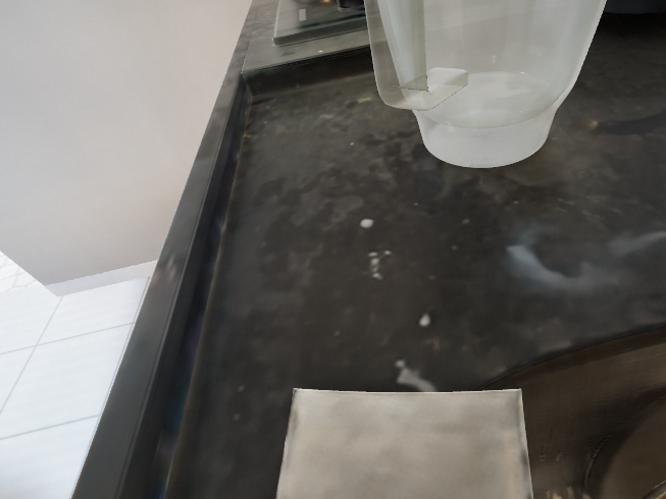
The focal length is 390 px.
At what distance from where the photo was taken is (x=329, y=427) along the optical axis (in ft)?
0.436

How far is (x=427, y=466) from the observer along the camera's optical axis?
116 millimetres

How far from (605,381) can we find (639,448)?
11.4 centimetres

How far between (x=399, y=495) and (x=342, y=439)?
0.083 feet

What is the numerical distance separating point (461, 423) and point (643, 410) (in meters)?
0.201

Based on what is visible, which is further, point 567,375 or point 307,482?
point 567,375

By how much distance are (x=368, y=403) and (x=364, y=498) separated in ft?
0.098

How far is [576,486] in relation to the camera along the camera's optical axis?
253 mm

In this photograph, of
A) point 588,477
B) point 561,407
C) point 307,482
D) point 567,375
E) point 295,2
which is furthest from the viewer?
point 295,2

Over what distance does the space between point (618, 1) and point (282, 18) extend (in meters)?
0.387

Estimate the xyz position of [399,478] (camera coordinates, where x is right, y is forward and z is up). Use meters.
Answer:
(0.022, 0.117, -0.072)

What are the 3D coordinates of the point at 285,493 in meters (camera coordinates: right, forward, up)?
(-0.013, 0.124, -0.077)

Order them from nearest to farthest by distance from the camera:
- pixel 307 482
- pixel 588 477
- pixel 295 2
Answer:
pixel 307 482
pixel 588 477
pixel 295 2

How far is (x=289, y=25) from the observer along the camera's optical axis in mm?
504

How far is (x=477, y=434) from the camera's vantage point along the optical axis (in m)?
0.119

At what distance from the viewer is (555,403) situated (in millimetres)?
208

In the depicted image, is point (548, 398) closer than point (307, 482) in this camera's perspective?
No

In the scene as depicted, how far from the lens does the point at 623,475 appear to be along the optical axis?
247 mm

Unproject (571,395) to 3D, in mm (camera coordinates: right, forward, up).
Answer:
(142, 204, -87)

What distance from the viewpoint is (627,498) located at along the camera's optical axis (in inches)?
9.38

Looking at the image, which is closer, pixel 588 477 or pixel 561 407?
pixel 561 407

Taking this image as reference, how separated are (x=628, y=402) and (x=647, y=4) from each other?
365 millimetres

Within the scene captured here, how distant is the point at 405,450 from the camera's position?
0.398 ft
